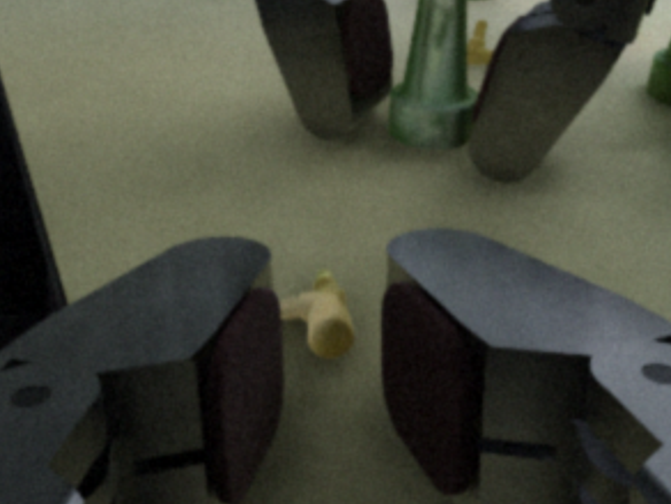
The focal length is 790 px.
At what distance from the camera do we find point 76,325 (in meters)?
0.12

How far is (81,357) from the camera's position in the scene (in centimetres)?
11.1

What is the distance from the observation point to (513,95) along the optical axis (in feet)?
0.74

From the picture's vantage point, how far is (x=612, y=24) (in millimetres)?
202

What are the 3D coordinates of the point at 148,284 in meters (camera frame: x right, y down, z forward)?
(-0.032, 0.005, 0.134)

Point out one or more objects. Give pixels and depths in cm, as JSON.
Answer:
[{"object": "yellow connector", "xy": [327, 323], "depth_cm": 16.9}]

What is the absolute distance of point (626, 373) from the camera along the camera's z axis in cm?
10.4

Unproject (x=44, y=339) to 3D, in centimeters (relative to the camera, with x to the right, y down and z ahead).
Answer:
(-4.3, 1.3, 11.6)

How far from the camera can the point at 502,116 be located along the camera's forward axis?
23.0cm

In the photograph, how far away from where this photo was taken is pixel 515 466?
0.394ft

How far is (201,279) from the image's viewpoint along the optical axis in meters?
0.14

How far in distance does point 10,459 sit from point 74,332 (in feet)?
0.11
